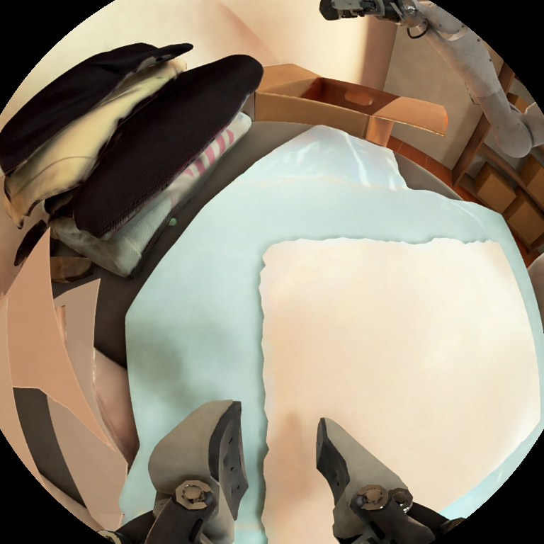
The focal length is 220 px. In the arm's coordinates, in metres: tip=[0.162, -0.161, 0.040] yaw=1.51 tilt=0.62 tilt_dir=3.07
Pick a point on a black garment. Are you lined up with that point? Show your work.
Black garment: pixel (159, 56)
Where the gripper would land if lowered straight down: (280, 415)
Error right in the image ≈ -0.098 m
Error up in the image ≈ 0.225 m
Image right, in the arm's axes = (cos(yaw), sin(yaw)) = (cos(1.51), sin(1.51)) = (0.061, 0.998)
Image up, in the arm's axes = (-sin(yaw), cos(yaw)) = (-0.998, 0.061)
Move = error right × image right + error up × image up = -0.098 × (0.061, 0.998) + 0.225 × (-0.998, 0.061) = (-0.231, -0.084) m
Target = tip + move = (0.162, -0.161) + (-0.231, -0.084) = (-0.069, -0.245) m
Distance to move = √((-0.231)² + (-0.084)²) = 0.246 m
Lined up (within 0.02 m)? 0.246 ≥ 0.02, so no
